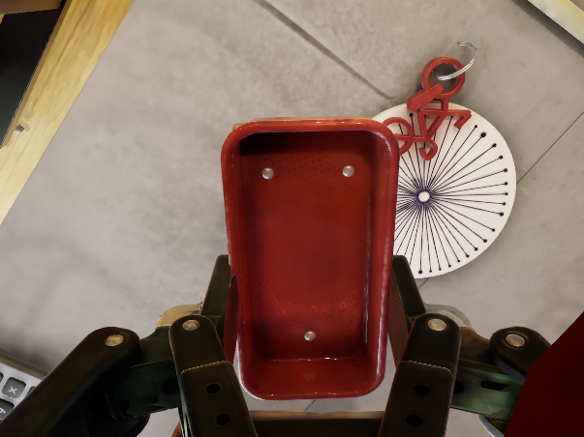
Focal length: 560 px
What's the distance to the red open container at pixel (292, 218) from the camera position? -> Somewhere near 182 millimetres.
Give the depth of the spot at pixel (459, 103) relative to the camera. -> Approximately 299 millimetres.
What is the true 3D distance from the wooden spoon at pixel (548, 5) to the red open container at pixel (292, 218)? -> About 185 millimetres apart.
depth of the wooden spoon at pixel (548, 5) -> Its depth is about 271 millimetres.
